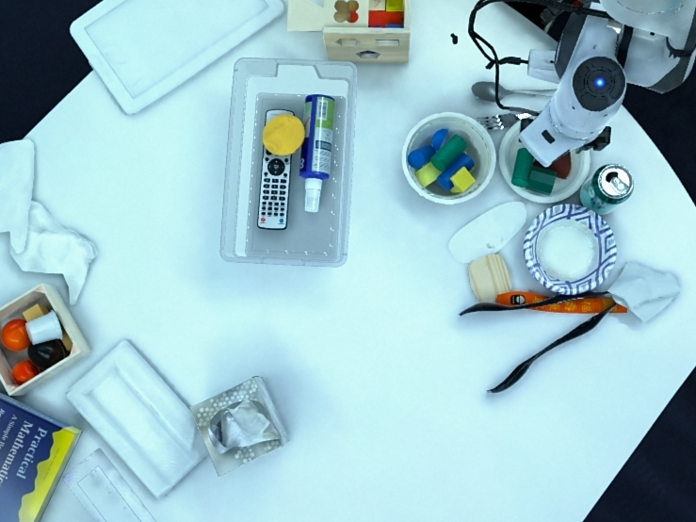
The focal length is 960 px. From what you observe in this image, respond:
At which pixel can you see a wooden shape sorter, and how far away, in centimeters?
[348, 34], 151.7 centimeters

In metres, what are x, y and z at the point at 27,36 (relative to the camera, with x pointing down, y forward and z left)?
(-0.580, 2.471, 0.826)

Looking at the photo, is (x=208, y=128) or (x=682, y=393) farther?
(x=682, y=393)

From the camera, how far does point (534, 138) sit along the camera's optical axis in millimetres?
1394

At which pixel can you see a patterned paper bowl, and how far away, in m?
(560, 250), 1.594 m

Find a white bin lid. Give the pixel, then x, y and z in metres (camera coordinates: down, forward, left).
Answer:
[134,65], at (-0.339, 1.661, 0.371)

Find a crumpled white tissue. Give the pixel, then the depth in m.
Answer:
[633, 287], 1.540 m

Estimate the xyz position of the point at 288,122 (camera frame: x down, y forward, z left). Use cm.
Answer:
(-23.0, 159.5, 9.9)

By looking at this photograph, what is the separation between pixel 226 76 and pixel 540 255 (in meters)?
0.618

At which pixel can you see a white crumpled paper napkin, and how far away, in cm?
[71, 261], 160.8 cm

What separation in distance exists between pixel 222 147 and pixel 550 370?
665mm

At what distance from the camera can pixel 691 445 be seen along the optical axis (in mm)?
2279

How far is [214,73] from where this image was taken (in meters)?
1.659

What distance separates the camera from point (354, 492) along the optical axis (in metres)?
1.561

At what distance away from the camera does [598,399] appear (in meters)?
1.565

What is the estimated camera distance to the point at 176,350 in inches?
63.02

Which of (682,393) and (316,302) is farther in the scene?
(682,393)

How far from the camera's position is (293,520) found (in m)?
1.559

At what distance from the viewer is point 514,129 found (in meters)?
1.609

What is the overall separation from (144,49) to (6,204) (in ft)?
1.161

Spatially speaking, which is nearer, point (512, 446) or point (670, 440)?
point (512, 446)

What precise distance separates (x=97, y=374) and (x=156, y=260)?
20.9cm
